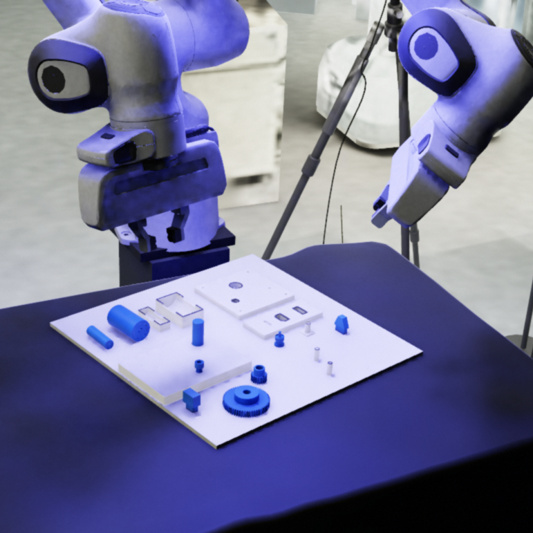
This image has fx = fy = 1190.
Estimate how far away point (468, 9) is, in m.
1.56
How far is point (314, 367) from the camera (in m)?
1.67
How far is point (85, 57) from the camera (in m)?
1.37
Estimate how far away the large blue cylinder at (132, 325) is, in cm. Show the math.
True size ≈ 6.6 cm
Edges: (109, 310), (147, 335)
Size in pixels = √((147 - 109)² + (335 - 310)²) = 45 px
Distance = focal length × true size / size in pixels = 1190 × 6.6 / 45 = 174.5 cm
